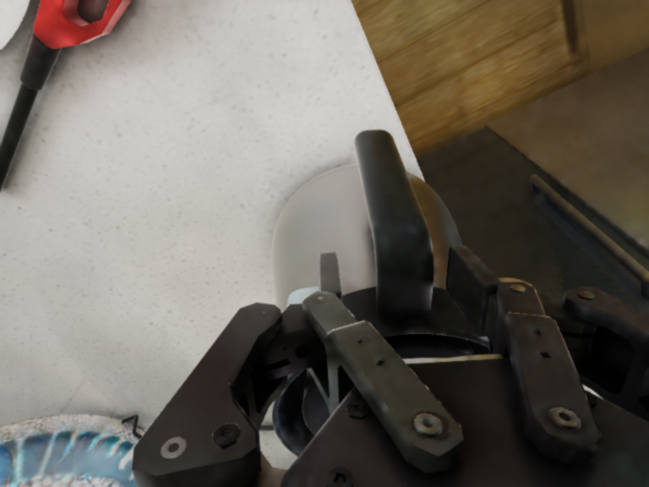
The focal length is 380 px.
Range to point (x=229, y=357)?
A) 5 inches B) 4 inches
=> B
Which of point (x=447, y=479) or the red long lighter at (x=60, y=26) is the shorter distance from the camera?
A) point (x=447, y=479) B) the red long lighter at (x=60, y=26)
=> A
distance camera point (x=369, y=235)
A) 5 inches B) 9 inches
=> B
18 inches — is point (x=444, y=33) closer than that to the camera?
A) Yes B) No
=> B
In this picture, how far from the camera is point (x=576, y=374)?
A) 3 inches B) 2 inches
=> A
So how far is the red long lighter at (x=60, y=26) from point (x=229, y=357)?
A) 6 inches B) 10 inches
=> B
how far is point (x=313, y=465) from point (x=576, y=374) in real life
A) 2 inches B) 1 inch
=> A
